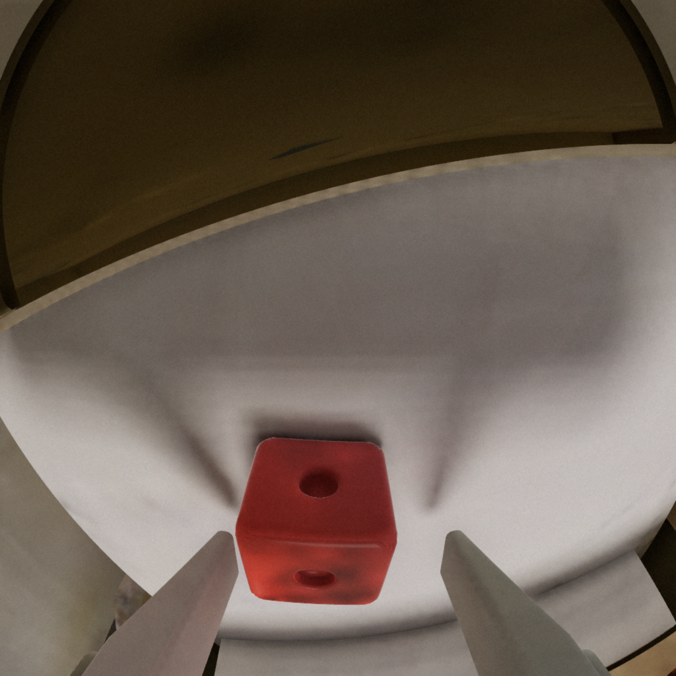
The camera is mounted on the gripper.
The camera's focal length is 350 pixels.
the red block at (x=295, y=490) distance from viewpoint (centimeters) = 7.0
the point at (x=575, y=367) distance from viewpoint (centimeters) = 8.2
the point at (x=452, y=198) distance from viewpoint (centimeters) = 6.6
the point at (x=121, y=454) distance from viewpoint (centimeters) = 9.4
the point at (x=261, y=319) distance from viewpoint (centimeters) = 7.7
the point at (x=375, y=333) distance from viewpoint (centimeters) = 7.8
